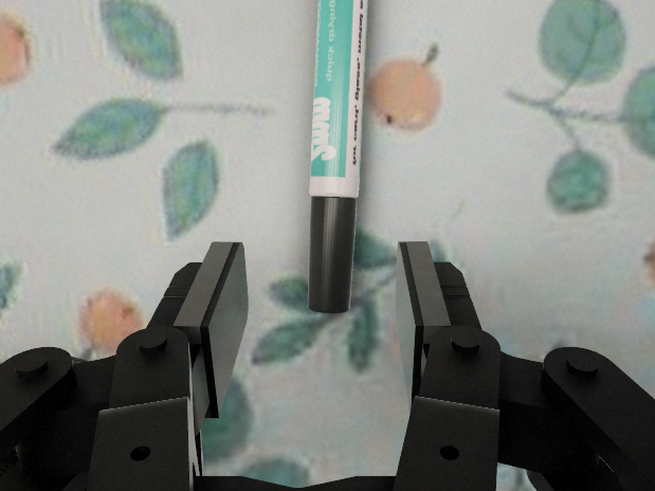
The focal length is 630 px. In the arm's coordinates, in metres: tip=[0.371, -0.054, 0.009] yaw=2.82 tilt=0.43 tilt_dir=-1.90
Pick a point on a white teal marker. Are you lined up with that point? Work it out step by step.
White teal marker: at (343, 177)
Going straight down, the gripper lands at: (327, 267)
Error right in the picture ≈ 0.005 m
Error up in the picture ≈ 0.028 m
Picture right, in the arm's axes = (cos(yaw), sin(yaw)) = (cos(2.82), sin(2.82)) = (-0.949, 0.316)
Picture up, in the arm's axes = (-sin(yaw), cos(yaw)) = (-0.316, -0.949)
Move = error right × picture right + error up × picture up = 0.005 × (-0.949, 0.316) + 0.028 × (-0.316, -0.949) = (-0.014, -0.025) m
Goal = tip + move = (0.371, -0.054) + (-0.014, -0.025) = (0.357, -0.079) m
Length of the move = √((-0.014)² + (-0.025)²) = 0.029 m
Lined up (within 0.02 m)? 0.029 ≥ 0.02, so no
